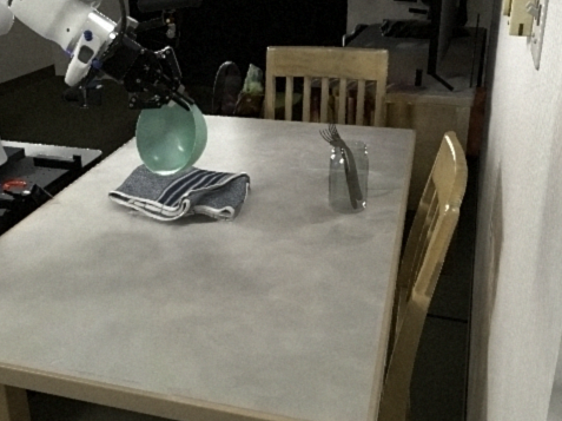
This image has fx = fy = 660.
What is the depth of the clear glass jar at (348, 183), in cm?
135.5
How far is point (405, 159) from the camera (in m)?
1.626
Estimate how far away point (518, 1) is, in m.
0.917
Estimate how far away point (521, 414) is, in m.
0.587
